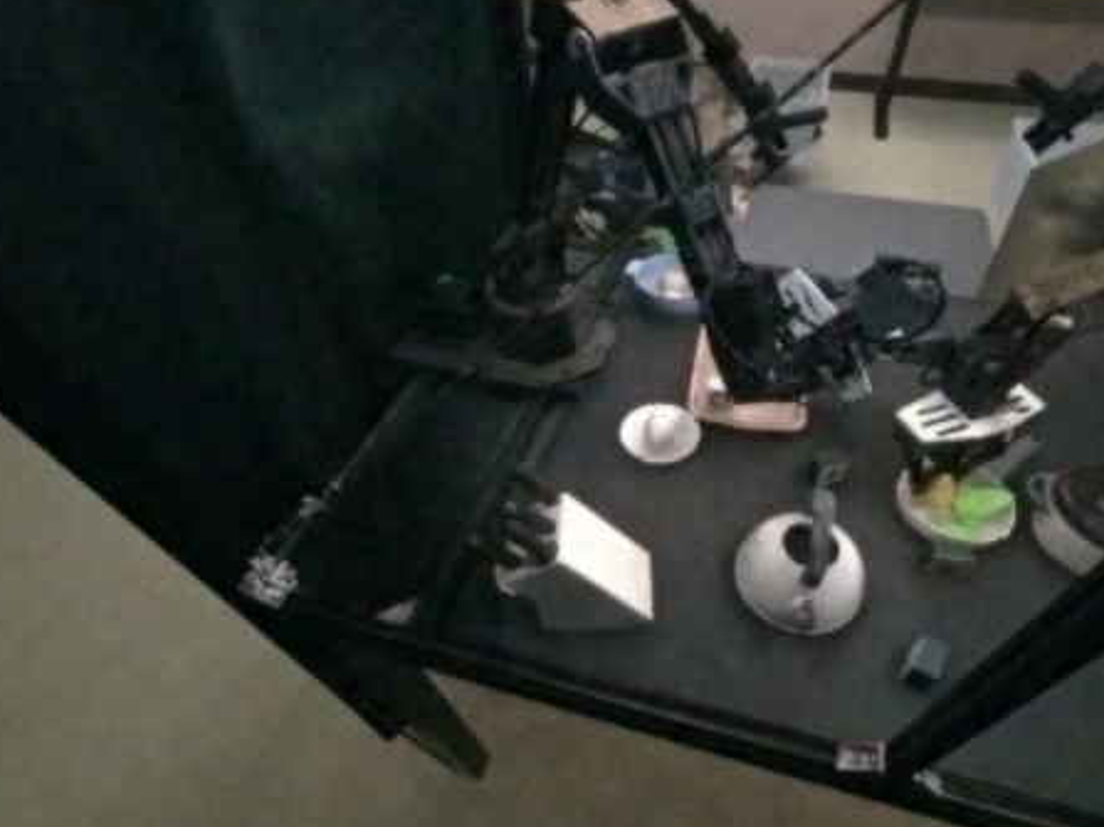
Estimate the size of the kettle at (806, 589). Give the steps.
Physical size ≈ 12.0 cm
Edge pixels: (774, 515), (826, 634)
Size in pixels = √((826 − 774)² + (634 − 515)²) = 130 px
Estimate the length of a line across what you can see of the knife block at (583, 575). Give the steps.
Physical size ≈ 11.1 cm
Edge pixels: (538, 617), (627, 535)
Size in pixels = √((627 − 538)² + (617 − 535)²) = 121 px
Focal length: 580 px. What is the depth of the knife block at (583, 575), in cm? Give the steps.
Depth = focal length × physical size / size in pixels = 580 × 11.1 / 121 = 53.2 cm
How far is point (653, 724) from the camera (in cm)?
50.5
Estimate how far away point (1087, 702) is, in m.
0.513
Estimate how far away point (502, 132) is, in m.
0.912
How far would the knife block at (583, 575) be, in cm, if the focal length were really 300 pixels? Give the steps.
Depth = focal length × physical size / size in pixels = 300 × 11.1 / 121 = 27.5 cm
